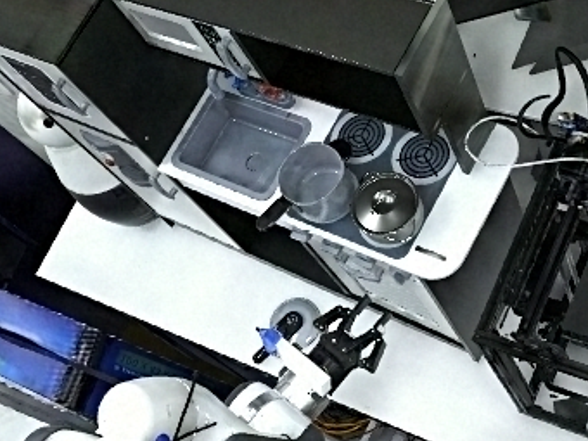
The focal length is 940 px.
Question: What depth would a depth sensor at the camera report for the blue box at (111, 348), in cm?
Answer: 229 cm

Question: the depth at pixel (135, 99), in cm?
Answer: 177 cm

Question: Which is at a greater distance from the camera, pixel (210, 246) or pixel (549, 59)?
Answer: Pixel (210, 246)

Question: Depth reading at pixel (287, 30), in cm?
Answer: 143 cm

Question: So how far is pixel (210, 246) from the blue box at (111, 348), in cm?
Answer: 36 cm

